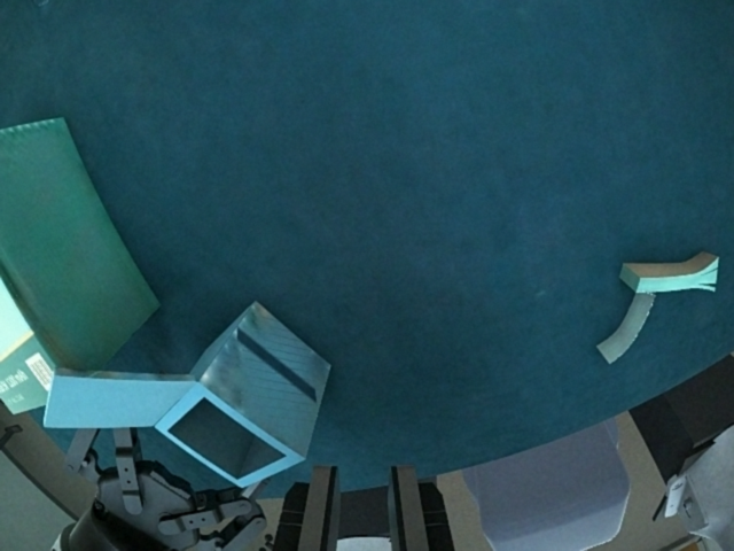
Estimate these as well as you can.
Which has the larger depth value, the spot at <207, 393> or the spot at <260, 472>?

spot at <260, 472>

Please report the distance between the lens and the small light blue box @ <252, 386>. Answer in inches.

7.2

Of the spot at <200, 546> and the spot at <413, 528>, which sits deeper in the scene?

spot at <200, 546>

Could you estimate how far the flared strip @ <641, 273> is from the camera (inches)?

7.0

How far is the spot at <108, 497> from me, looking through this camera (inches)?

6.6

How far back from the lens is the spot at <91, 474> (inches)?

6.7

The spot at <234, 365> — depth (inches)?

7.1

